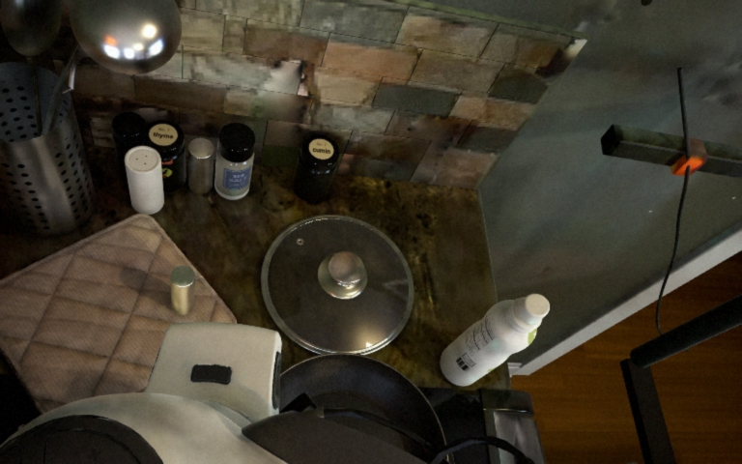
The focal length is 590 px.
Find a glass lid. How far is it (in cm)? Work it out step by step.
Position in the image: (350, 289)
Opposite edges: (260, 284), (413, 284)
Size in pixels = 413 − 260 = 153 px
True size ≈ 19.2 cm
Distance = focal length × true size ÷ size in pixels = 590 × 19.2 ÷ 153 = 74.0 cm
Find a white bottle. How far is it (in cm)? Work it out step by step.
Position in the image: (464, 360)
Opposite edges: (473, 324), (504, 361)
Size in pixels = √((504 − 473)² + (361 − 324)²) = 48 px
True size ≈ 5.1 cm
Distance = focal length × true size ÷ size in pixels = 590 × 5.1 ÷ 48 = 62.7 cm
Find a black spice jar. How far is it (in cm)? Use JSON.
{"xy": [154, 137], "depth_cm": 67.4}
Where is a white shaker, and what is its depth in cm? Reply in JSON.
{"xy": [151, 179], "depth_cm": 66.2}
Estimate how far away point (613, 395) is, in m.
1.822
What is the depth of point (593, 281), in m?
1.226
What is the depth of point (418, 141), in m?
0.772
